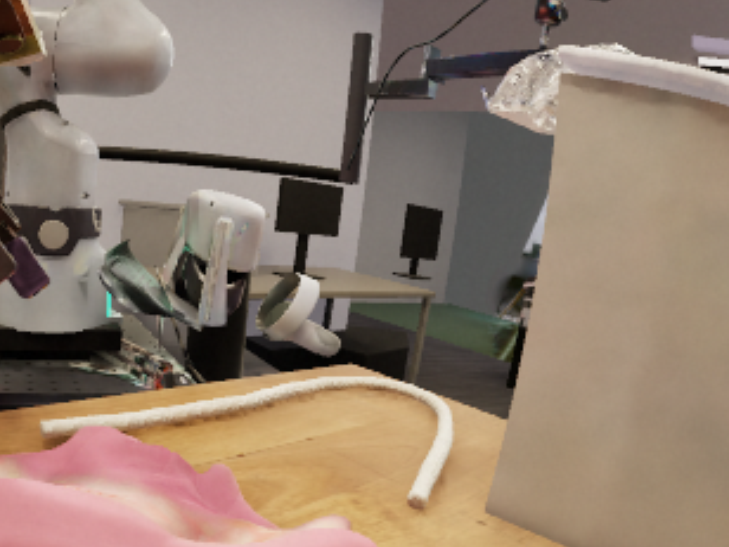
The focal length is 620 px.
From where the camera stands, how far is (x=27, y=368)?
2.040 ft

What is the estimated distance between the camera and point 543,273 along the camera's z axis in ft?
1.199

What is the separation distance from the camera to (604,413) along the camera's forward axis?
34.2cm

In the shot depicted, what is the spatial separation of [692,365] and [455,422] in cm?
27.9

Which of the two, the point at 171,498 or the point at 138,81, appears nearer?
the point at 171,498

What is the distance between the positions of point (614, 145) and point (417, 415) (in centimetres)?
31.8

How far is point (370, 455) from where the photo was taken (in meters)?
0.445

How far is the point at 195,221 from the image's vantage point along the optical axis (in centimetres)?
68.5

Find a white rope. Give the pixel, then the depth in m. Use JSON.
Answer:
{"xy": [443, 443], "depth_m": 0.440}

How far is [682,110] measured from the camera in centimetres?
31.8

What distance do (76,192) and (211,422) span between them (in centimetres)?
34.8

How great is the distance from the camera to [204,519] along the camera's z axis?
0.260 metres

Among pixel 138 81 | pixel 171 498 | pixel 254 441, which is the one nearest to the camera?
pixel 171 498

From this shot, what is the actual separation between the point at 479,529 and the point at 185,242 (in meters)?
0.492

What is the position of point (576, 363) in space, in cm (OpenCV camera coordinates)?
(12.6, 4.8, 35.3)

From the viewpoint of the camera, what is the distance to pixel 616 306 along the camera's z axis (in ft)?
1.117

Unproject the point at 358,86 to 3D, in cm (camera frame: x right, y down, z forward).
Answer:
(0.0, -32.0, 104.6)

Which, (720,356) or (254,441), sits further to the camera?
(254,441)
